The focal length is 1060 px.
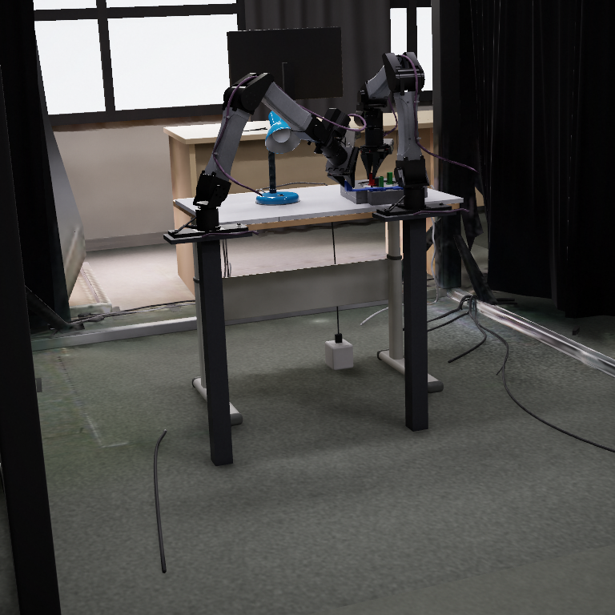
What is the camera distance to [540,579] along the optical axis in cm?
235.4

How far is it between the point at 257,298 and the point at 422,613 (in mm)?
1594

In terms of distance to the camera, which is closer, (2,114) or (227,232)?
(2,114)

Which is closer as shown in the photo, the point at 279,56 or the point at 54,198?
the point at 54,198

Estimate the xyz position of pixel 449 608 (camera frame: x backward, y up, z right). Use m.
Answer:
(-2.250, -0.640, 0.302)

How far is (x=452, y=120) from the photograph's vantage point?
454.5cm

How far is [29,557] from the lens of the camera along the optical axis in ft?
7.209

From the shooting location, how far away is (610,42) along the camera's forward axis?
365.8 centimetres

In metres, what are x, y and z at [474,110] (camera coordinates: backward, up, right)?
(-4.695, 0.875, 0.740)

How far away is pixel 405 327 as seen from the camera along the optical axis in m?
3.184

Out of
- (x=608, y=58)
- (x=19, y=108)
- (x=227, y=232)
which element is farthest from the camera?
(x=19, y=108)

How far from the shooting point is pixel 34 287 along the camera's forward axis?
4237mm

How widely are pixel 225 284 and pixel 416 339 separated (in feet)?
2.453

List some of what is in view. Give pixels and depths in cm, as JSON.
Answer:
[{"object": "blue desk lamp", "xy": [283, 137], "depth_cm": 323.7}]

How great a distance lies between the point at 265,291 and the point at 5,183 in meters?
1.677

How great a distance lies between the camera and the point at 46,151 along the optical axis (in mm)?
4355

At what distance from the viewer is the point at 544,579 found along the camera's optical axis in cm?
235.3

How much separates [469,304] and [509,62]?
3.329ft
